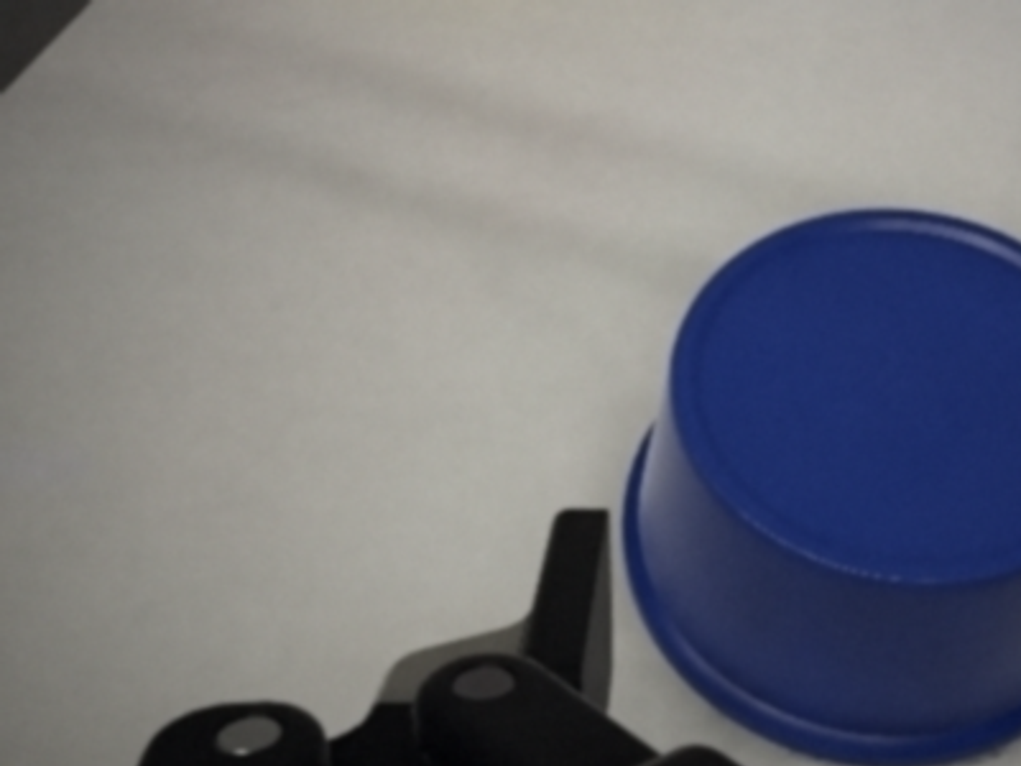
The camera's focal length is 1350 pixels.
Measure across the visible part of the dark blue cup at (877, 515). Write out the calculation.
Physical size ≈ 7.8 cm
Endpoints: (850, 765), (911, 209)
Apparent size = √((911 − 850)² + (765 − 209)²) = 559 px
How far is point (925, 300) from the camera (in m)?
0.185
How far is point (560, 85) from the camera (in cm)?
27.1
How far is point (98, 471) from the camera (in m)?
0.218
